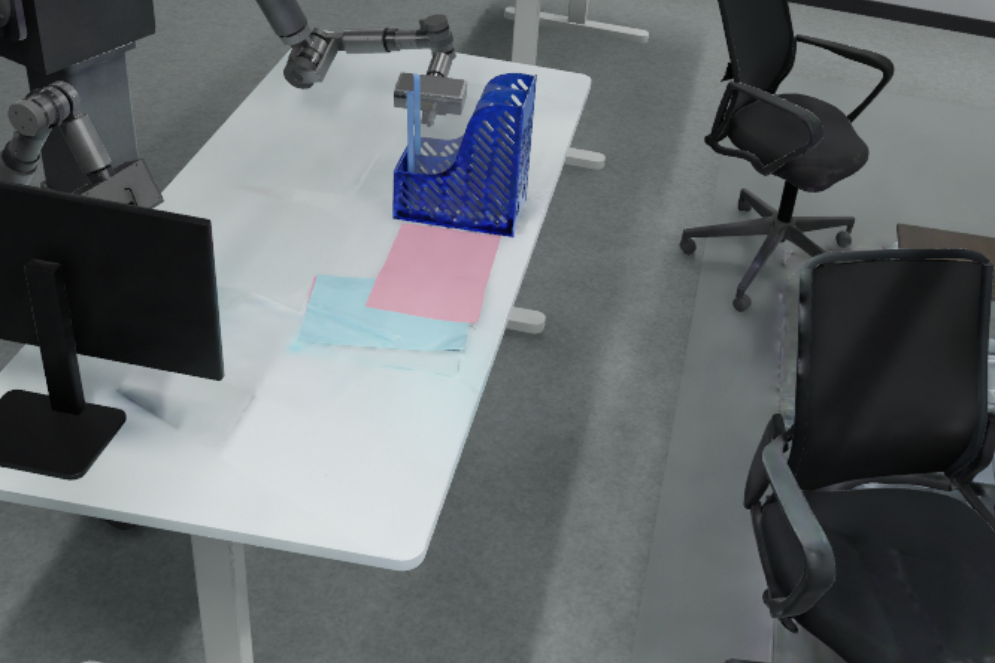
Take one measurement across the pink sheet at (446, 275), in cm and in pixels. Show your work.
Physical size ~ 21.6 cm
Edge pixels: (383, 264), (487, 282)
Size in the image = sqrt((487 - 383)**2 + (282 - 264)**2) = 106 px
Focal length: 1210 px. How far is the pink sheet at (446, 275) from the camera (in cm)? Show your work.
Distance from the camera = focal length * physical size / size in the image = 1210 * 21.6 / 106 = 246.6 cm
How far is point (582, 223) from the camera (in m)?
4.12
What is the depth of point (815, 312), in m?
2.23
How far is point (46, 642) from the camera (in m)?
2.51
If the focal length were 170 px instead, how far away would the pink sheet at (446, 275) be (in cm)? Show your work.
Distance from the camera = focal length * physical size / size in the image = 170 * 21.6 / 106 = 34.6 cm
